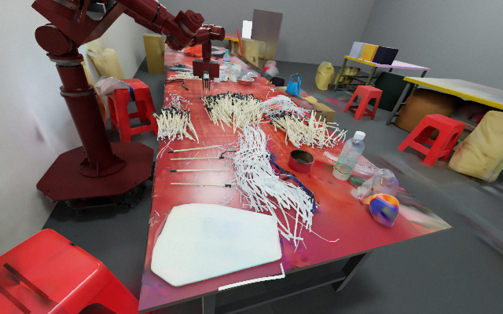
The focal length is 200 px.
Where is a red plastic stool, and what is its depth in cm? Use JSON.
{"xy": [118, 107], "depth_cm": 176.4}
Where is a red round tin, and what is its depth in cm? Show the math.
Pixel: (299, 165)
Opposite edges: (289, 157), (312, 165)
Size in pixels = √((312 − 289)² + (165 − 157)²) = 24 px
Real size ≈ 9.7 cm
Distance = focal length × real size / size in pixels = 200 × 9.7 / 24 = 80.8 cm
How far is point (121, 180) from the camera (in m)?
1.205
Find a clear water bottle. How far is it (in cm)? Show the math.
Pixel: (345, 156)
Opposite edges: (338, 178), (358, 138)
Size in pixels = √((358 − 338)² + (178 − 138)²) = 45 px
Real size ≈ 17.1 cm
Distance = focal length × real size / size in pixels = 200 × 17.1 / 45 = 76.0 cm
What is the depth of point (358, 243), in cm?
57.2
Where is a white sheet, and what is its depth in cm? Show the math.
Pixel: (200, 256)
Opposite edges: (152, 252), (274, 221)
Size in pixels = √((274 − 152)² + (252 − 221)²) = 126 px
Real size ≈ 31.9 cm
Distance = focal length × real size / size in pixels = 200 × 31.9 / 126 = 50.6 cm
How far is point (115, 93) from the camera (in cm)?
171.0
